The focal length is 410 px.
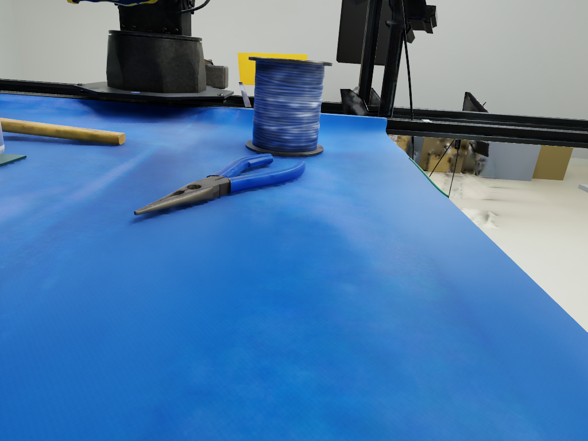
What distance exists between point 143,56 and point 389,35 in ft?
1.041

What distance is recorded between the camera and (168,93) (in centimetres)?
53.9

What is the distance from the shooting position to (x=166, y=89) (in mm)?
542

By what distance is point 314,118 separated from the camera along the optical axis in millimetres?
398

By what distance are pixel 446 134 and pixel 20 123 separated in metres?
0.492

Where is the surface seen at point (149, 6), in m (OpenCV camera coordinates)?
(-0.191, -0.282, 0.545)

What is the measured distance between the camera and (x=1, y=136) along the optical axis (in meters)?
0.306

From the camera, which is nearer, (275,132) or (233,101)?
(275,132)

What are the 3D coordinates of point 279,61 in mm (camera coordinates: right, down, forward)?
(-13, -139, 363)

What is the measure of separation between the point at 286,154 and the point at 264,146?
2.5cm

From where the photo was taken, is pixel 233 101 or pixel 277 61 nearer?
pixel 277 61

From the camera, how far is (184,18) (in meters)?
0.553

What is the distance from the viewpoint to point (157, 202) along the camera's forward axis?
235 mm

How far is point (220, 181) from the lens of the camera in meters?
0.275

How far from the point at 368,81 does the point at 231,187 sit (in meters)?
0.501

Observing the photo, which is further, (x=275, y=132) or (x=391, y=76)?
(x=391, y=76)

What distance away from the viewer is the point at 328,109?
28.37 inches
